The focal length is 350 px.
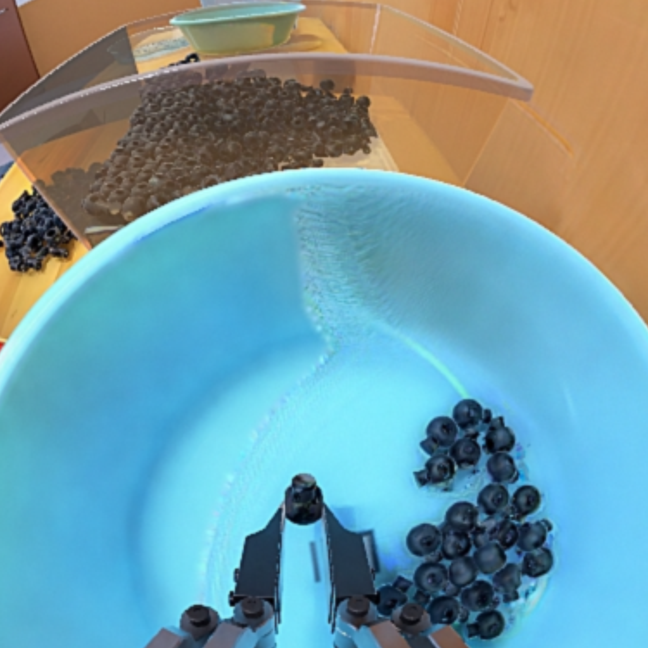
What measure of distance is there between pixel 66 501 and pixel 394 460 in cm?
15.9

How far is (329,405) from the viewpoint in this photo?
18.3cm

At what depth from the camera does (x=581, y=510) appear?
0.127 m

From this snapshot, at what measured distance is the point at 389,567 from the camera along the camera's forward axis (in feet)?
0.457

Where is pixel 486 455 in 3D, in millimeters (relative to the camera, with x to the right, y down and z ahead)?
(93, 74, 172)

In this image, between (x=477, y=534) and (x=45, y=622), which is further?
(x=477, y=534)

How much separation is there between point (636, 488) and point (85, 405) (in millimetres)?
254

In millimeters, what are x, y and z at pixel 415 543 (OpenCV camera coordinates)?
(44, 102, 135)

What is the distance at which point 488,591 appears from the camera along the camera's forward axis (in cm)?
12.0

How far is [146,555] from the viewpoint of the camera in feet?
0.420

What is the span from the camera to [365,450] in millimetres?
171

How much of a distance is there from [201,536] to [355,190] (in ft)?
0.588

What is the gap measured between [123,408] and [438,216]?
0.167 metres

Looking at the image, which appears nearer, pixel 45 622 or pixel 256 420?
pixel 45 622

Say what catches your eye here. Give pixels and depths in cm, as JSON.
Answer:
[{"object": "small dark ball", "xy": [438, 481], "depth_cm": 15.1}]

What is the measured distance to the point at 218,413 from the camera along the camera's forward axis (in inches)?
6.92

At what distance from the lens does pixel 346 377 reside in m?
0.192

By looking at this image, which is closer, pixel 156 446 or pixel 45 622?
pixel 45 622
